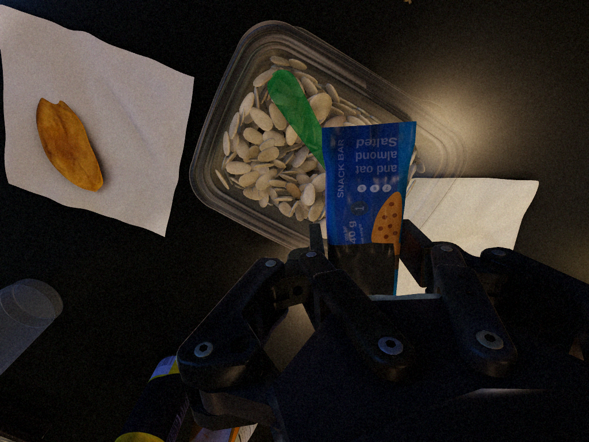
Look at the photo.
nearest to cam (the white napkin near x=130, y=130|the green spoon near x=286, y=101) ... the green spoon
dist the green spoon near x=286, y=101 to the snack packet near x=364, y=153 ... 9.7 centimeters
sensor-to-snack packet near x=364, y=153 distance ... 14.1 centimeters
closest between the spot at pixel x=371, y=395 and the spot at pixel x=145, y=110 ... the spot at pixel x=371, y=395
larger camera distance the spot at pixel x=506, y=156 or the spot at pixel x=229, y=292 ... the spot at pixel x=506, y=156
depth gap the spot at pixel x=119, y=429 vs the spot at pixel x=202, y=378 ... 37.0 centimeters
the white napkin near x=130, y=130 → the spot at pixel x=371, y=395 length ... 29.7 centimeters
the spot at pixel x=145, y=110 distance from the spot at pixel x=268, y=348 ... 31.1 centimeters
